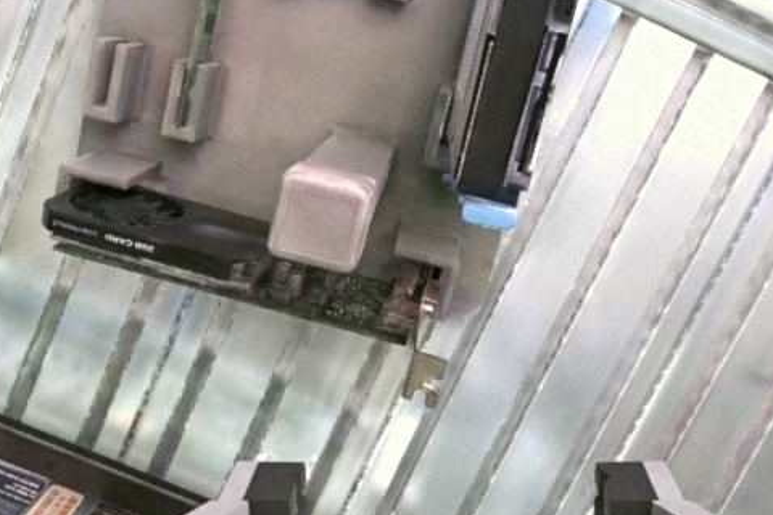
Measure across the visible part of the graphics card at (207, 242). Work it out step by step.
Physical span ≈ 16.5 cm
Edges: (74, 186), (418, 332)
Span in pixels = √((418 - 74)² + (332 - 186)²) = 374 px
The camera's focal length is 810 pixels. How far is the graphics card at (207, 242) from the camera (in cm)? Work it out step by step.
Distance from the camera = focal length · physical span / span in pixels = 810 · 16.5 / 374 = 35.7 cm
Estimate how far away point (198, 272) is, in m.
0.32
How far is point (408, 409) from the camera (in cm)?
42.3
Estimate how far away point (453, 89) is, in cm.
38.4
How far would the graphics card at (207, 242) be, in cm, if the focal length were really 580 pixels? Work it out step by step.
Distance from the camera = focal length · physical span / span in pixels = 580 · 16.5 / 374 = 25.6 cm
